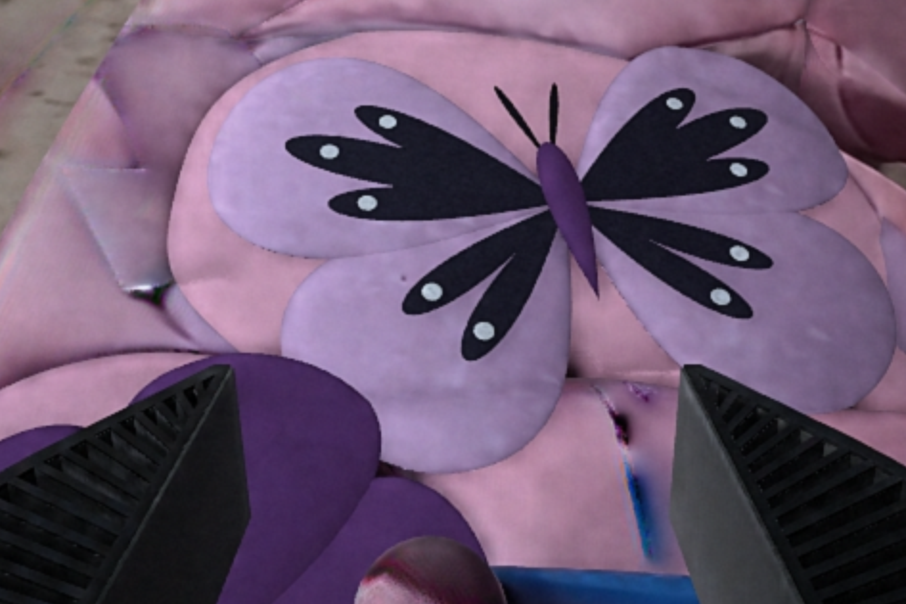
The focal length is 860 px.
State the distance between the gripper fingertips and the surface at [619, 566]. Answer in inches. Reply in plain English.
Distance from the claw tips to the surface at [619, 566] is estimated at 9.5 in.
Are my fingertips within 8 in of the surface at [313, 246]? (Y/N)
N
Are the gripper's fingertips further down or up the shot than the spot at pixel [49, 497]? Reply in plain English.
In the shot, the gripper's fingertips appear further up.
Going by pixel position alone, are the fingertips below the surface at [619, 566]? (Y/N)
N.
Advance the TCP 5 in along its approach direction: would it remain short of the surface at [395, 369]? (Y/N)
Y
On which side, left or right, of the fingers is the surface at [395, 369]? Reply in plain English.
The surface at [395, 369] is positioned to the gripper's left.
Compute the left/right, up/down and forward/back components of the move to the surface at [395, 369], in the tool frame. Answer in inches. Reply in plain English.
Using the gripper's own axes, the move from the fingertips to the surface at [395, 369] is 1.3 in to the left, 4.6 in down and 9.6 in forward.
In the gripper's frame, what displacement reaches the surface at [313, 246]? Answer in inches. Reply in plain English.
The TCP reaches the surface at [313, 246] after a tool-frame translation of 3.1 in to the left, 2.8 in down and 11.6 in forward.
